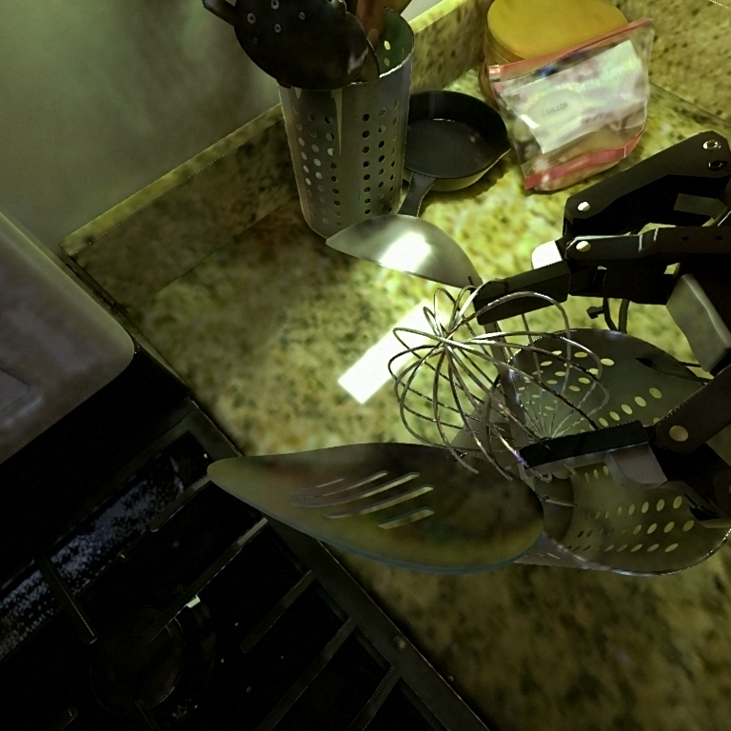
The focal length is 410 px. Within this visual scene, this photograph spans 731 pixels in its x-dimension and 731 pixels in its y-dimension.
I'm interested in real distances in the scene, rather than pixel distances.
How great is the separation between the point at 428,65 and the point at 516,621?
630 millimetres

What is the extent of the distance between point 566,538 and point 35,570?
436 millimetres

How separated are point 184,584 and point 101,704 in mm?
91

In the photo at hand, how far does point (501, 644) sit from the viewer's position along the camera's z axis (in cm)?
31.8

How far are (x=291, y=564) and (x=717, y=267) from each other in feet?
1.08

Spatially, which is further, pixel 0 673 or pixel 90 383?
pixel 0 673

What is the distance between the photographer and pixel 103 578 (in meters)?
0.36

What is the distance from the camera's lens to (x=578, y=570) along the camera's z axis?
339 mm

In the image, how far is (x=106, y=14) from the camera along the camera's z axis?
286mm

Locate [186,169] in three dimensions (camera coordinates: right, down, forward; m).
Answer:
(-0.171, -0.187, 0.390)

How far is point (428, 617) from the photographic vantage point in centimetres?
32.6

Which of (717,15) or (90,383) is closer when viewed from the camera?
(90,383)

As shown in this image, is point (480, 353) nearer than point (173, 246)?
Yes

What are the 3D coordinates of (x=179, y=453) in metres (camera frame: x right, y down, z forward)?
(-0.170, 0.080, 0.373)

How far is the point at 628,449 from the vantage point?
129 millimetres

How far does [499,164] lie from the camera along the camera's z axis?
0.53m

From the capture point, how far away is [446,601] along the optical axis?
33.0 centimetres
